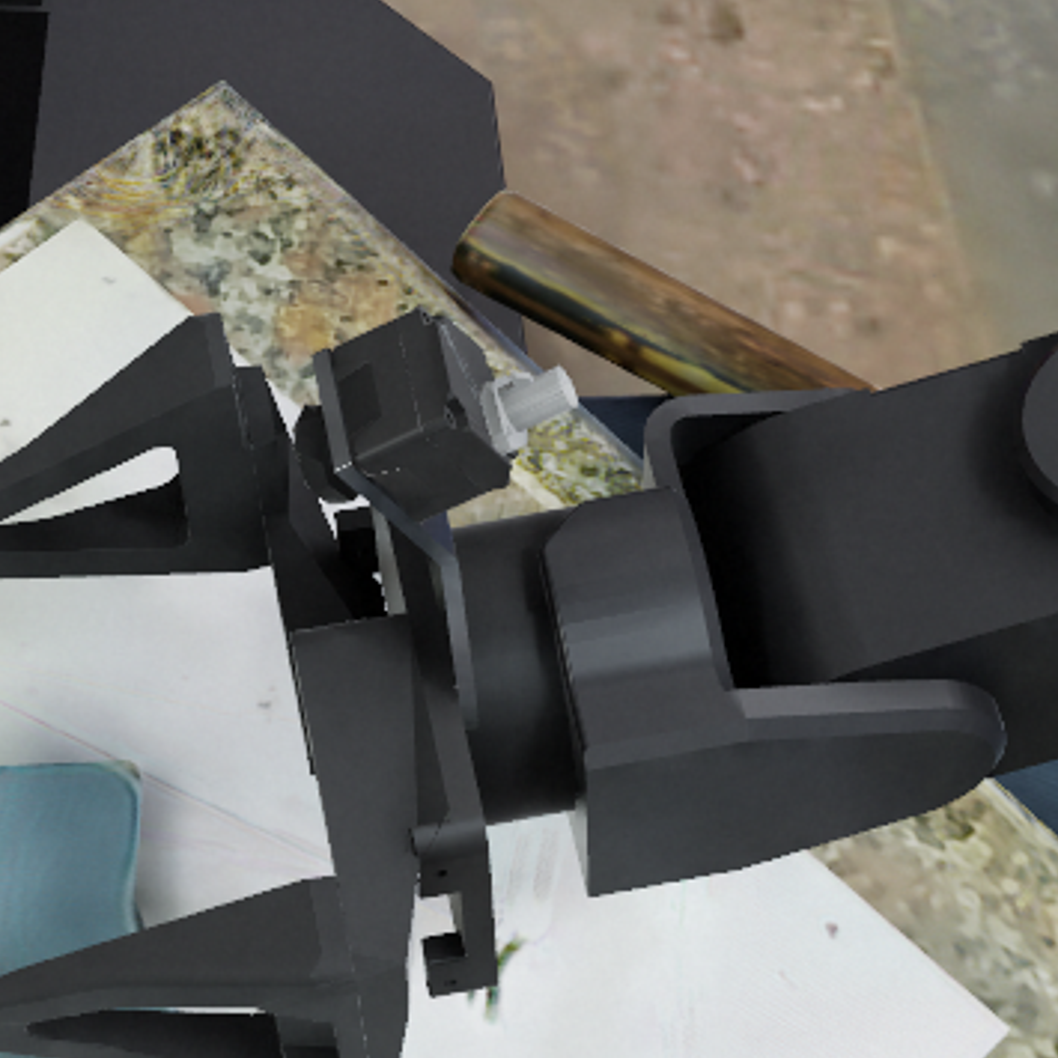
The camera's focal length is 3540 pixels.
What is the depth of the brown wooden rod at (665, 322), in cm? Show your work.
Physical size ≈ 2.7 cm
Edge pixels: (637, 375), (687, 283)
Size in pixels = √((687 − 637)² + (375 − 283)²) = 105 px
Depth = focal length × physical size / size in pixels = 3540 × 2.7 / 105 = 91.0 cm
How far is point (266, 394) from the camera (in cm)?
69.9
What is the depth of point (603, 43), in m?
1.936
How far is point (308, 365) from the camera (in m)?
0.835
